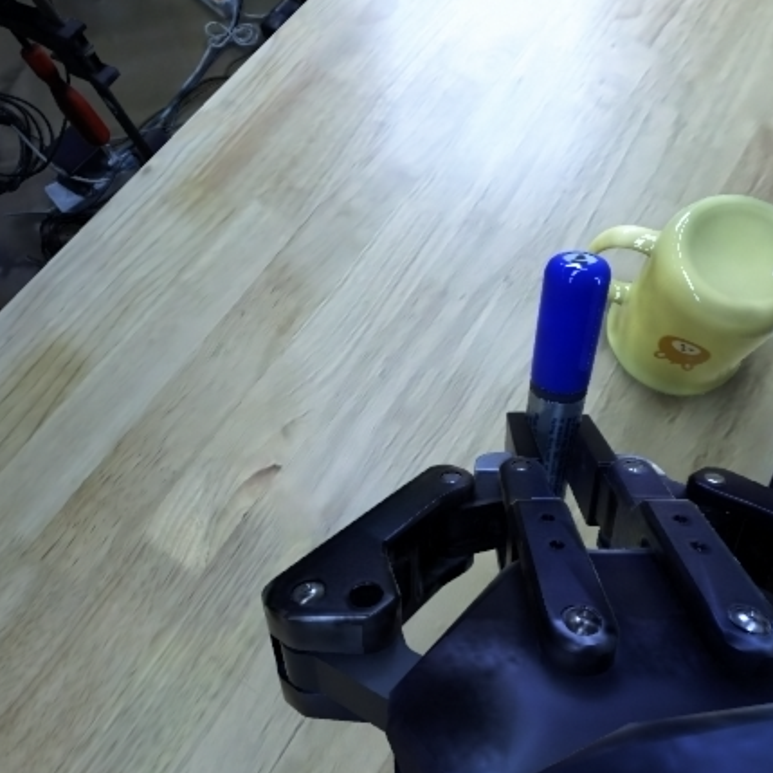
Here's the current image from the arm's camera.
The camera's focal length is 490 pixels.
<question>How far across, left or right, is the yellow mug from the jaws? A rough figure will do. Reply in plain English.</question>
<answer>Something like 0.12 m to the right.</answer>
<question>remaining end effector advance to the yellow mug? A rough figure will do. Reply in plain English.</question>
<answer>Close to 0.11 m.</answer>
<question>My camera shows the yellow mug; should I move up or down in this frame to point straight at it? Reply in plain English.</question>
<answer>Move up in the image.</answer>
